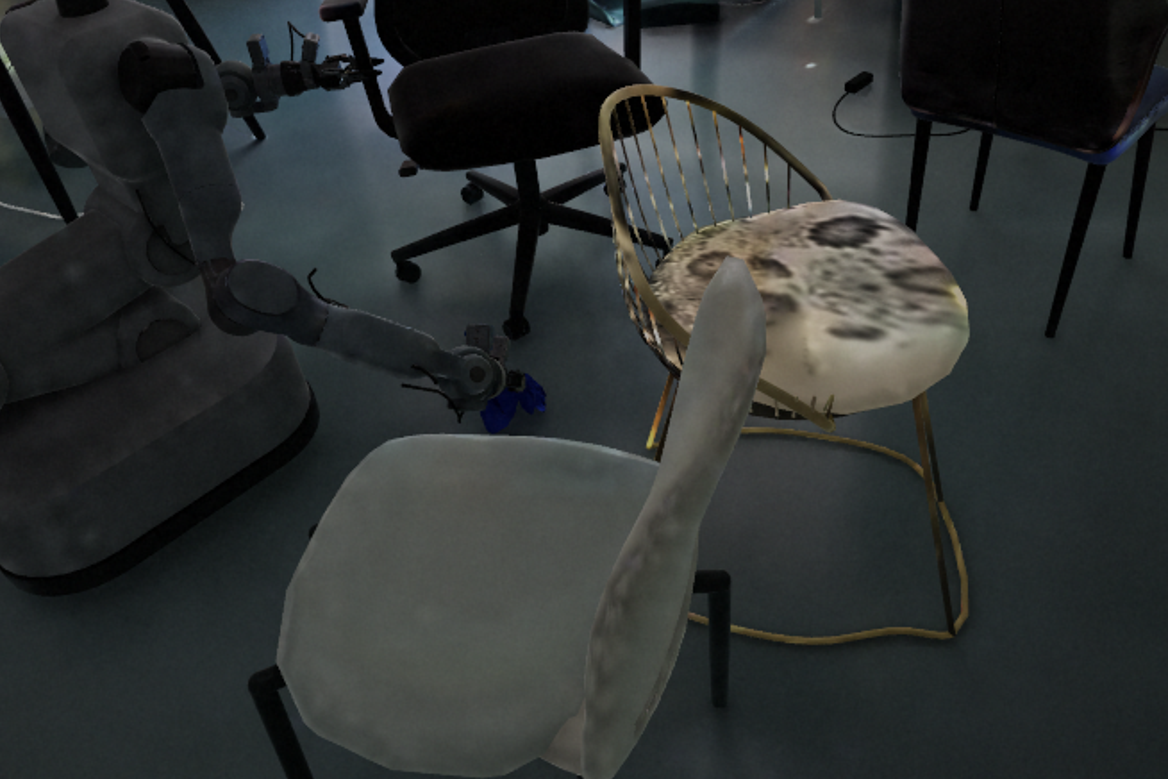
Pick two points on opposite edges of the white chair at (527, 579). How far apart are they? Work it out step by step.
Actual size ≈ 49.2 cm
Endpoints: (309, 534), (730, 621)
Size in the image = √((730 - 309)² + (621 - 534)²) = 430 px
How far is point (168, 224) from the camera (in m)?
1.58
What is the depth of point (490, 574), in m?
0.98
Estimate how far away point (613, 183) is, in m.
1.14
